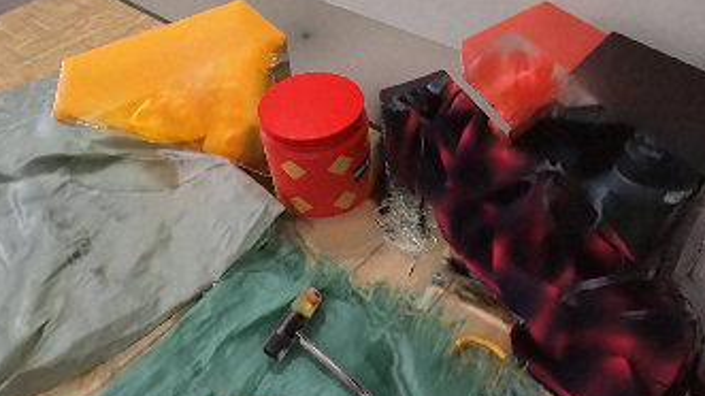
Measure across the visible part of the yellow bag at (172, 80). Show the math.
Physical size ≈ 26.2 cm
Opposite edges: (162, 159), (181, 19)
Apparent size = sqrt((181 - 162)^2 + (159 - 19)^2) = 141 px
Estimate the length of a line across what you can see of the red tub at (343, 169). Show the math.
Physical size ≈ 15.5 cm
Opposite edges: (272, 177), (370, 159)
Apparent size = sqrt((370 - 272)^2 + (177 - 159)^2) = 100 px
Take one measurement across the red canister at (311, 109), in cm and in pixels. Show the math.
Physical size ≈ 16.0 cm
Opposite edges: (257, 109), (363, 109)
Apparent size = 363 - 257 = 106 px
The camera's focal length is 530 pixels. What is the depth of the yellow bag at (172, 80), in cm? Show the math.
Distance = focal length * physical size / apparent size = 530 * 26.2 / 141 = 98.5 cm
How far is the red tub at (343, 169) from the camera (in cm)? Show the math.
Distance = focal length * physical size / apparent size = 530 * 15.5 / 100 = 82.2 cm
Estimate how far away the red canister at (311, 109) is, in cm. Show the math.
Distance = focal length * physical size / apparent size = 530 * 16.0 / 106 = 80.0 cm
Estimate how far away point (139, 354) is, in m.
0.71
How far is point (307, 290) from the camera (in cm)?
71.0
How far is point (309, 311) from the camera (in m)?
0.70
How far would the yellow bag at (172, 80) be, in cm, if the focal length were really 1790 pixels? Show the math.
Distance = focal length * physical size / apparent size = 1790 * 26.2 / 141 = 332.6 cm
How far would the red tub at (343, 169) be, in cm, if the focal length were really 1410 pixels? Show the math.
Distance = focal length * physical size / apparent size = 1410 * 15.5 / 100 = 218.6 cm
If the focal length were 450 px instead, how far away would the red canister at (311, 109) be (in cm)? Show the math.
Distance = focal length * physical size / apparent size = 450 * 16.0 / 106 = 67.9 cm
